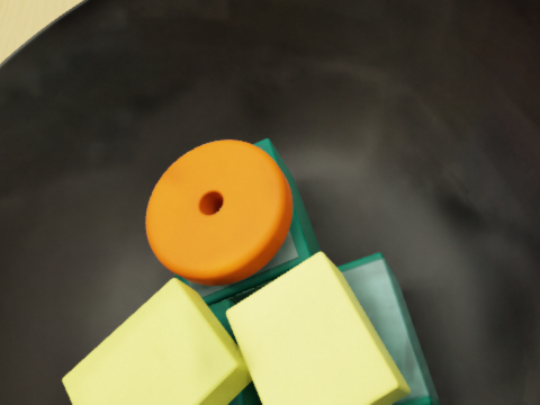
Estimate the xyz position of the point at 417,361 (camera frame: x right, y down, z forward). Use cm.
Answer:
(3.1, 3.3, 9.7)

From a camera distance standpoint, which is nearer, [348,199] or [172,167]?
[172,167]

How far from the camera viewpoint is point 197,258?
0.115m

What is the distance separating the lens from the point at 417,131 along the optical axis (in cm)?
13.7

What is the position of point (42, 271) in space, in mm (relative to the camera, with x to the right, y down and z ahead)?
(-70, 21, 149)

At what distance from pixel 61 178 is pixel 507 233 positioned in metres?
0.132

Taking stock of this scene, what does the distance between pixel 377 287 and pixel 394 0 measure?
7.1cm

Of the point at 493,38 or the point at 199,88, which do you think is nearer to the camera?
the point at 493,38

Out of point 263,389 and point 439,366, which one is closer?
point 263,389

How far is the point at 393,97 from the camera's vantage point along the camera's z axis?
0.138m

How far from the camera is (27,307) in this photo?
14.4cm

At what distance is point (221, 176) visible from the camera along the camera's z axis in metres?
0.122

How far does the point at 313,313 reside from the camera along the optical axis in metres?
0.094

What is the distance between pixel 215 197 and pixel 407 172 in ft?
0.195

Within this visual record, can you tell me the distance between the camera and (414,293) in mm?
130

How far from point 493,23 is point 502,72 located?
0.012 meters

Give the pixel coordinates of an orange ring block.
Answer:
(173,230)

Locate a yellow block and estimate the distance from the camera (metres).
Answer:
(305,315), 0.094 metres

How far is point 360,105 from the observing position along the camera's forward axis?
0.146 m
